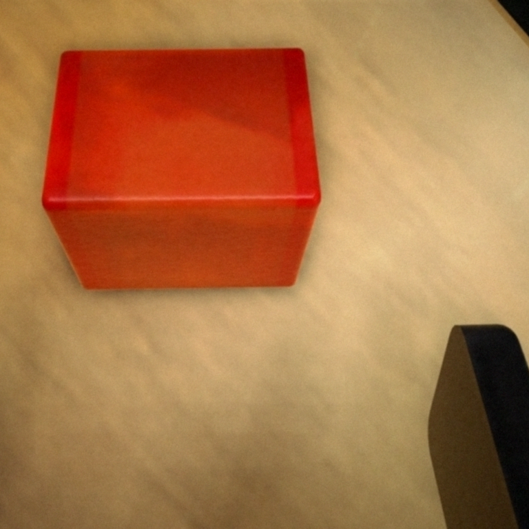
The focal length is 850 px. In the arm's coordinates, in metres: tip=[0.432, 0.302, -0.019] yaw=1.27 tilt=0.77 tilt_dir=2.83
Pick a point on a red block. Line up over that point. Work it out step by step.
Red block: at (208, 170)
Spot straight below the gripper: (208, 330)
Error right in the picture ≈ 0.000 m
Error up in the picture ≈ 0.024 m
Picture right, in the arm's axes = (cos(yaw), sin(yaw)) = (cos(1.27), sin(1.27)) = (0.296, 0.955)
Picture up, in the arm's axes = (-sin(yaw), cos(yaw)) = (-0.955, 0.296)
Move = error right × picture right + error up × picture up = 0.000 × (0.296, 0.955) + 0.024 × (-0.955, 0.296) = (-0.023, 0.007) m
New position = tip + move = (0.432, 0.302) + (-0.023, 0.007) = (0.409, 0.309) m
Length of the move = √((-0.023)² + 0.007²) = 0.024 m
Lined up to begin with (within 0.02 m)? 0.024 ≥ 0.02, so no
